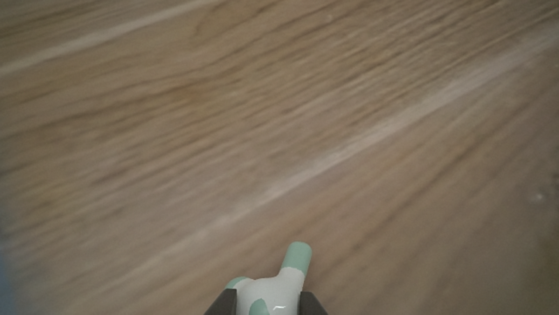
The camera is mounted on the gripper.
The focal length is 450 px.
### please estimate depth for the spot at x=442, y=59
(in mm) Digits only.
203

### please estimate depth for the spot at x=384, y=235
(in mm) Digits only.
153

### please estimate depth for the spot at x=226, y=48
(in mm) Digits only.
200

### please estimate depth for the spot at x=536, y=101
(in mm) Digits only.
192

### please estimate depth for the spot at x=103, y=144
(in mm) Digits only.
167

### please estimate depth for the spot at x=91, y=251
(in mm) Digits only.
144

